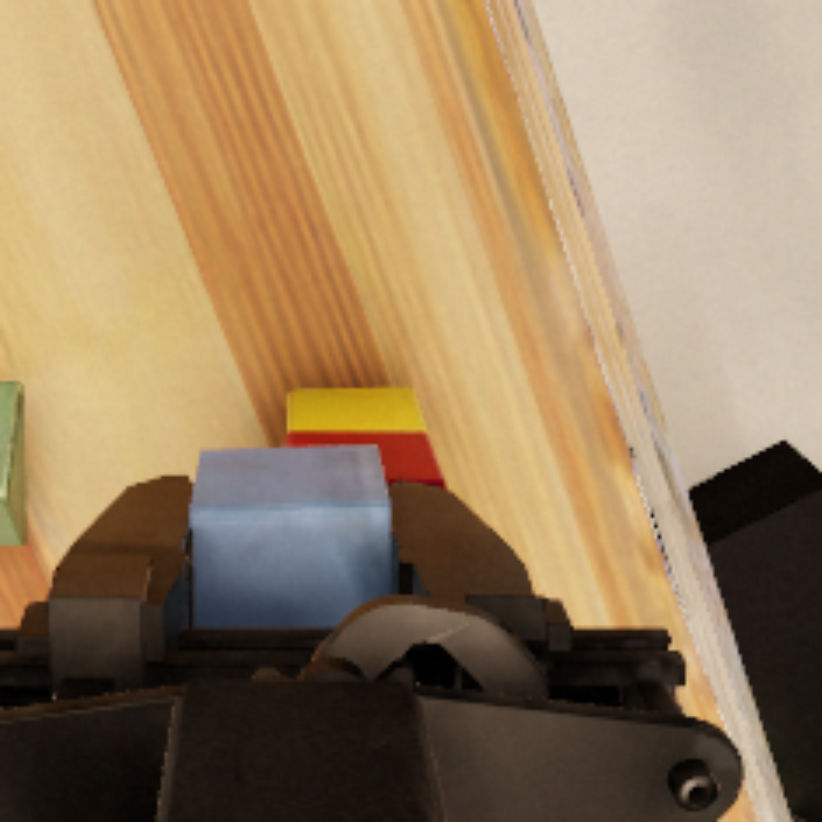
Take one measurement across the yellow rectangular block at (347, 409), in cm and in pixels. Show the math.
Physical size ≈ 2.9 cm
Endpoints: (287, 409), (419, 409)
Apparent size = 419 − 287 = 132 px
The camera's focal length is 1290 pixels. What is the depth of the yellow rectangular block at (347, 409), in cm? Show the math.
Distance from the camera = focal length × physical size / apparent size = 1290 × 2.9 / 132 = 28.3 cm
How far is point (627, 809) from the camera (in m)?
0.150
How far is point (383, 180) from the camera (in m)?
0.281
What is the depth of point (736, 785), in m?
0.149
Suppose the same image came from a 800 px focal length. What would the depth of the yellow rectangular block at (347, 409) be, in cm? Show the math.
Distance from the camera = focal length × physical size / apparent size = 800 × 2.9 / 132 = 17.6 cm
